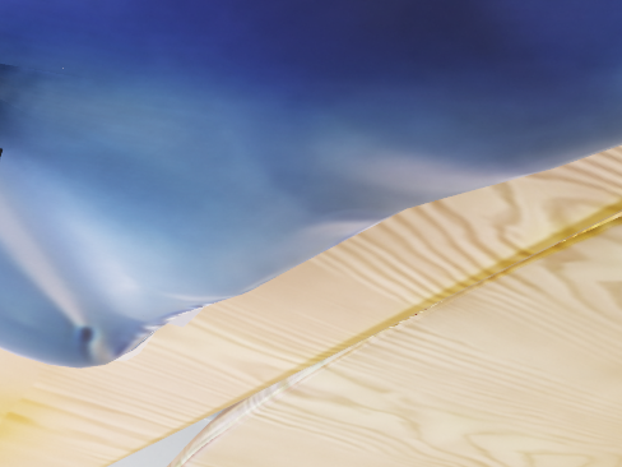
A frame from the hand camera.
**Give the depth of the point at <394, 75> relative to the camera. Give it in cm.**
14.8 cm.

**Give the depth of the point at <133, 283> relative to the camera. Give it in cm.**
26.1 cm.

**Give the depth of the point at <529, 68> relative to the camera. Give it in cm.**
14.3 cm.

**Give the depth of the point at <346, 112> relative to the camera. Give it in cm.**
15.9 cm.

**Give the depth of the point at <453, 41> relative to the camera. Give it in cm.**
13.9 cm.

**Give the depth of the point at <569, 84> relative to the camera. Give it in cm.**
14.7 cm.

